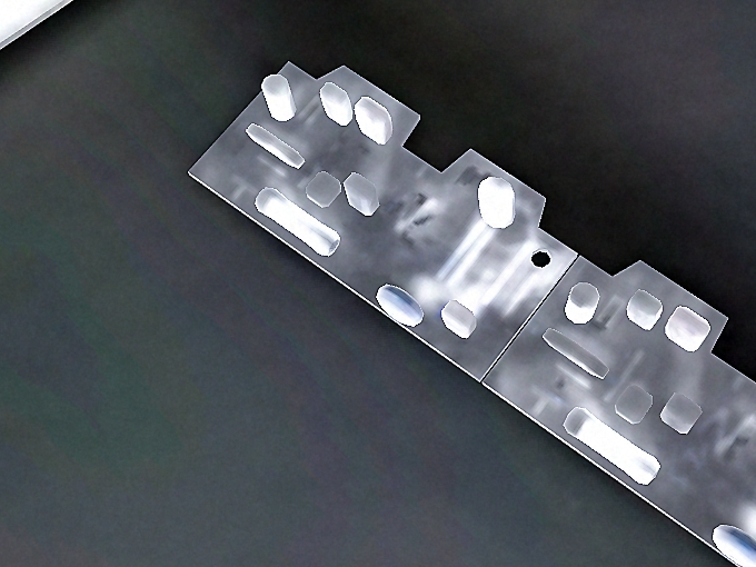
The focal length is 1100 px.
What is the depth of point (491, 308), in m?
0.220
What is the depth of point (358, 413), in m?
0.216
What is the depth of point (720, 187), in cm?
22.9
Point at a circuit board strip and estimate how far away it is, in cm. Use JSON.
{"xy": [440, 282], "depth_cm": 22.2}
